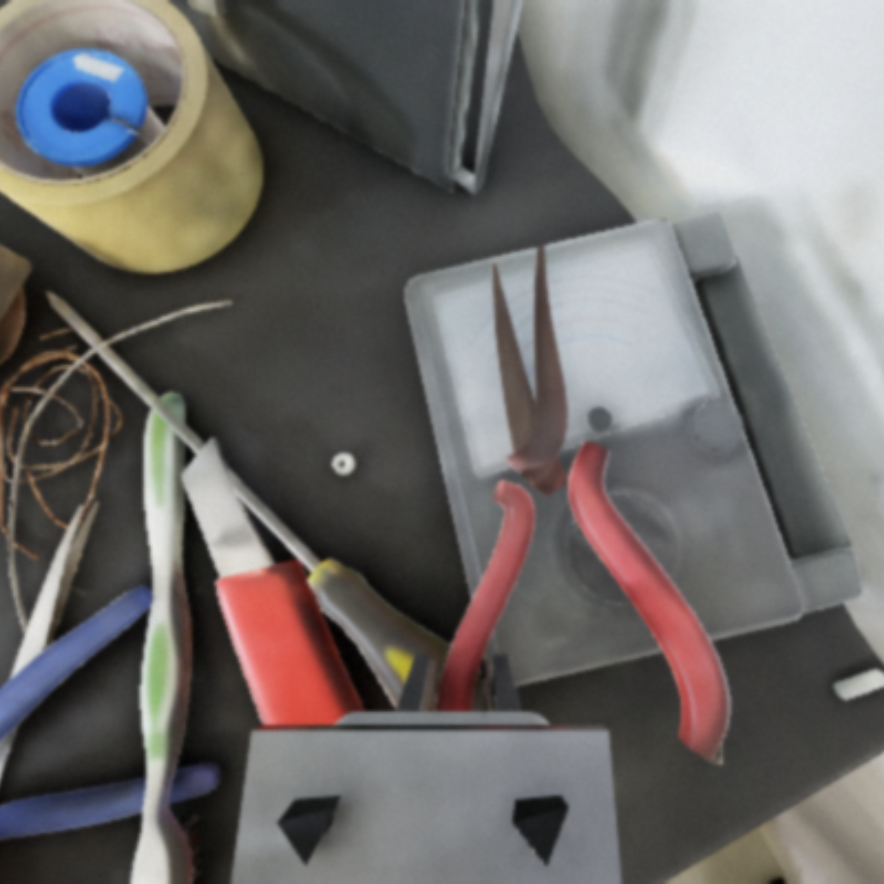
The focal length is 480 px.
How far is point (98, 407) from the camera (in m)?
0.21
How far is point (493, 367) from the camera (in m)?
0.18
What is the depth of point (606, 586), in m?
0.17
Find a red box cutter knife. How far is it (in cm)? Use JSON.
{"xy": [277, 606], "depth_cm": 18.8}
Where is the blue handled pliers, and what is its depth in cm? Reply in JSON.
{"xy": [32, 814], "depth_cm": 18.3}
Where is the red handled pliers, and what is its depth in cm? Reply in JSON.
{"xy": [659, 613], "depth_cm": 12.7}
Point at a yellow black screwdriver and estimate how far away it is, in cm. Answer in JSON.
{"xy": [379, 619], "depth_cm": 18.1}
